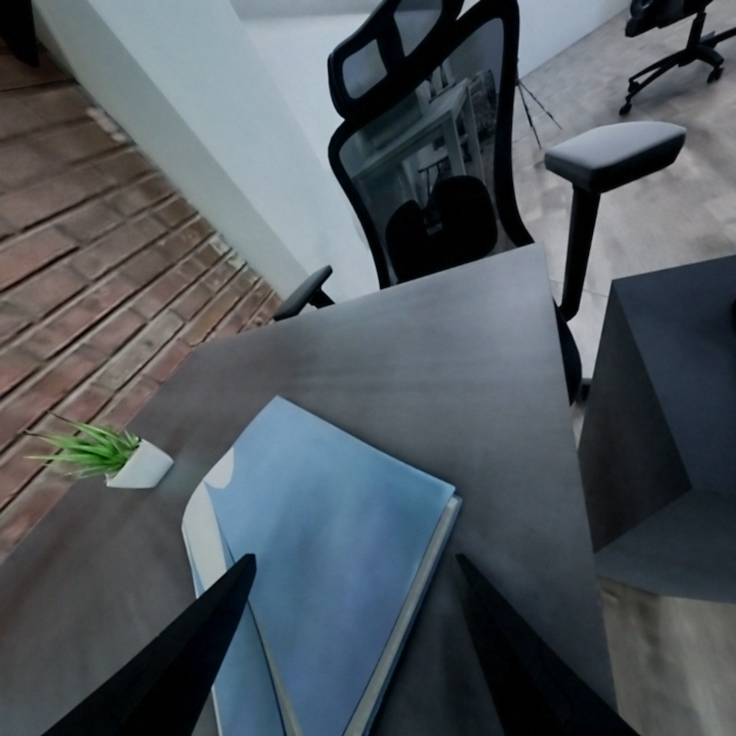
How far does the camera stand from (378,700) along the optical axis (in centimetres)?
9.6

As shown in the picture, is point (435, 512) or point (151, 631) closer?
point (435, 512)

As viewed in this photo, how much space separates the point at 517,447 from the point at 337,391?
163 millimetres

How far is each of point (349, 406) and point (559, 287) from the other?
4.370 feet

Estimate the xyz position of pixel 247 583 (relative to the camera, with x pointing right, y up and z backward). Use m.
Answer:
(-0.049, -0.088, -0.095)

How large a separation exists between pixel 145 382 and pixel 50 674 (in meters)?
0.544

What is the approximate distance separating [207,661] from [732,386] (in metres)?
0.236

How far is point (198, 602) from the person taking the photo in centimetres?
7.8

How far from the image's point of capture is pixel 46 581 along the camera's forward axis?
319 mm

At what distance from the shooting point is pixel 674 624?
472 mm

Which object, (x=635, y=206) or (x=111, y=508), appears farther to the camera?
(x=635, y=206)

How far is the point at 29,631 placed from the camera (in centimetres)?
26.9

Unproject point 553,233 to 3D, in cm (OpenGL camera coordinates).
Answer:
(106.3, 77.3, -132.8)

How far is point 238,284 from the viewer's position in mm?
816

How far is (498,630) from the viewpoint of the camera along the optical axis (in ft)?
0.231

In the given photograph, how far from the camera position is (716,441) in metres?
0.099

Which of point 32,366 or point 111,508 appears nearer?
point 111,508
